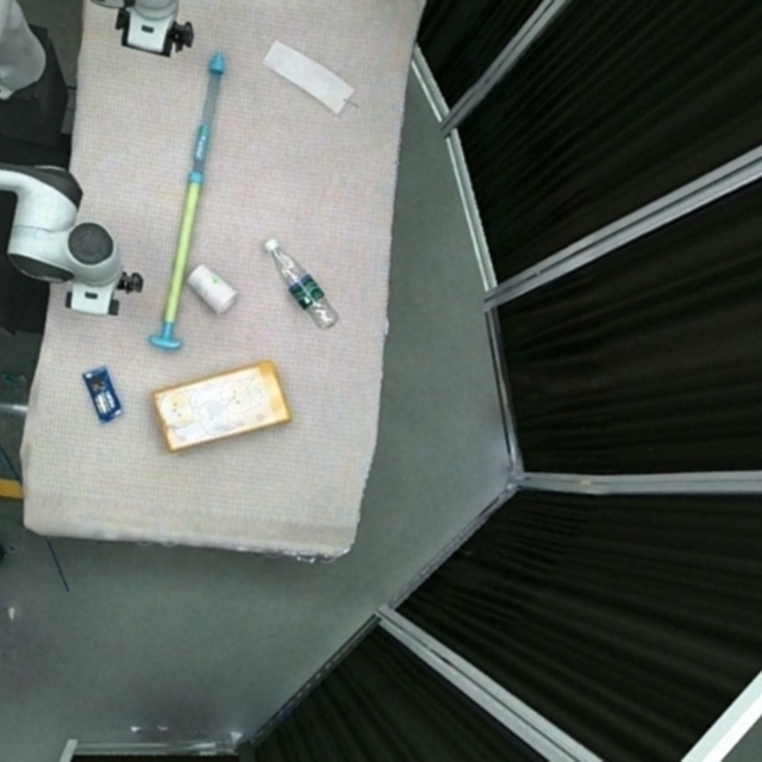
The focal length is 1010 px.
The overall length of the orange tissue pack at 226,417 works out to 0.27 meters.
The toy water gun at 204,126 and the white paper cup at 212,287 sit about 0.37 meters from each other.
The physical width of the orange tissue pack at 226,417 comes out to 0.14 meters.
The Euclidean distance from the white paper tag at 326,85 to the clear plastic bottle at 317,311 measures 0.53 meters.
